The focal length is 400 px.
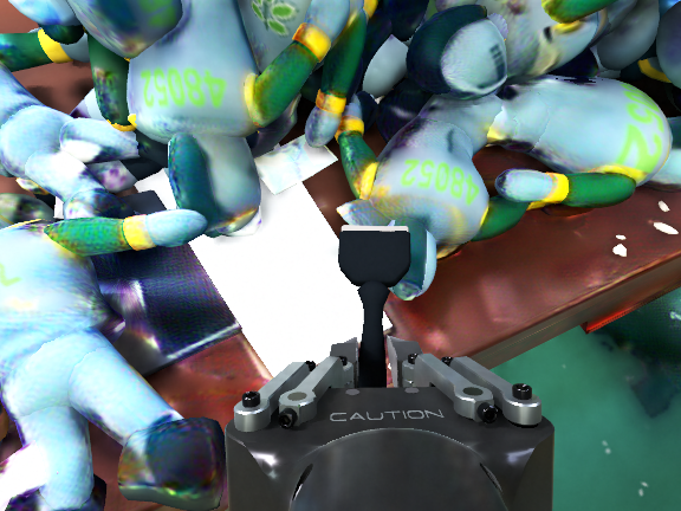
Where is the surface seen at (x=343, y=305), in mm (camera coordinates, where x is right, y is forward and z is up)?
(3, 310, -39)

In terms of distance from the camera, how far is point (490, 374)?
0.129 m

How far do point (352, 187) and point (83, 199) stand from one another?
19.7 cm

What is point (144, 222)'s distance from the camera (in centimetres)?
25.5

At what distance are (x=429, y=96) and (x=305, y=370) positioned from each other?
0.261m

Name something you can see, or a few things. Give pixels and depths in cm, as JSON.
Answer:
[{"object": "black brush", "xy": [370, 250], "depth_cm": 24.1}]

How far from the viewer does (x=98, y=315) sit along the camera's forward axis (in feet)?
0.829

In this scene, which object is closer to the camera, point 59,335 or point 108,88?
point 59,335

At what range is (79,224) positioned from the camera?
0.259 metres

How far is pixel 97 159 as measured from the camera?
0.321 m

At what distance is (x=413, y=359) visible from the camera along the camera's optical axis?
0.521 ft

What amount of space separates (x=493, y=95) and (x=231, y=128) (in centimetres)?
20.1

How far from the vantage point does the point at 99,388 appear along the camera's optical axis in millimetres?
226

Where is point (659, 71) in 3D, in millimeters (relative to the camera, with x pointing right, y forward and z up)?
(240, 296, 138)

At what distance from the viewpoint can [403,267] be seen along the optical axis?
23.5cm

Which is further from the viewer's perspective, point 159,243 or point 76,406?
point 159,243

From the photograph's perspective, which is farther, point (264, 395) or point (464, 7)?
point (464, 7)
